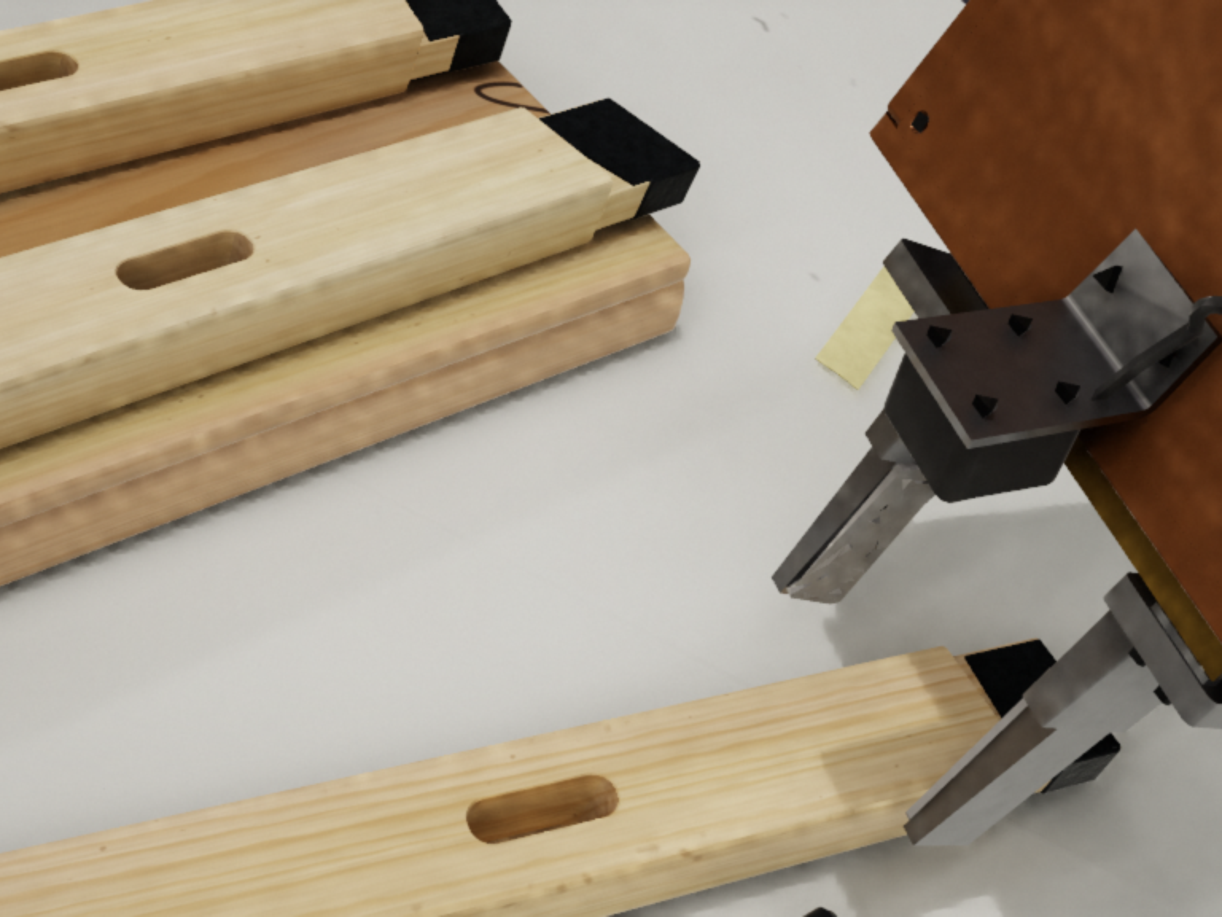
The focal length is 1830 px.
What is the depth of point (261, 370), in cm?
40.7
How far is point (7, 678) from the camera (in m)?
0.370
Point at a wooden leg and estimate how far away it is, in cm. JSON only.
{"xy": [46, 370], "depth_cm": 36.5}
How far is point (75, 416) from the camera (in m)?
0.379
